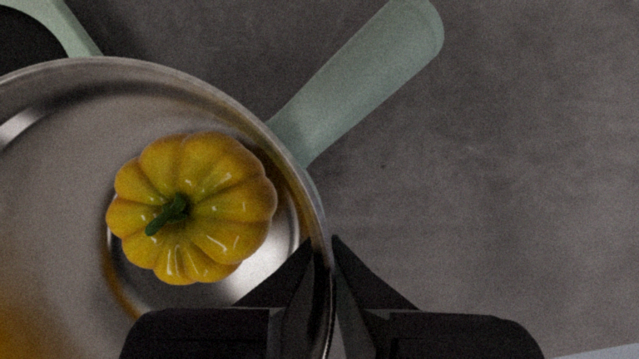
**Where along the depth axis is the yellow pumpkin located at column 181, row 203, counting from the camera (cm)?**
11.8

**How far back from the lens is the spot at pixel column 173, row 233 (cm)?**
12.1

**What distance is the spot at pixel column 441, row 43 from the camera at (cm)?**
11.1

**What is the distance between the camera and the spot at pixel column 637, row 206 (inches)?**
12.3

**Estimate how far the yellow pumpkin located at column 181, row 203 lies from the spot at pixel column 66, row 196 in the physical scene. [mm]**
80

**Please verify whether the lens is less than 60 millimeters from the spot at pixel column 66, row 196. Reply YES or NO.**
NO

